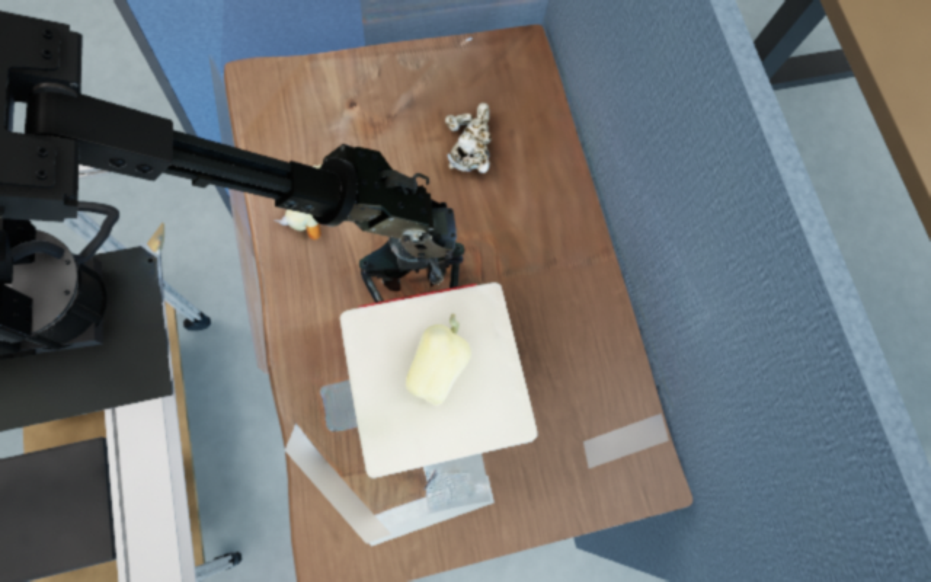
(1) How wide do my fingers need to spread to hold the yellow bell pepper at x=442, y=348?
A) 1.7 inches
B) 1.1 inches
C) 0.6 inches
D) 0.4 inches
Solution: A) 1.7 inches
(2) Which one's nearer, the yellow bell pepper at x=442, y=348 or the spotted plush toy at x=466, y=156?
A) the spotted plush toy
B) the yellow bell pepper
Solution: B) the yellow bell pepper
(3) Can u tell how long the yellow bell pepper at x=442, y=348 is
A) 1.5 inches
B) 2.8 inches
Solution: B) 2.8 inches
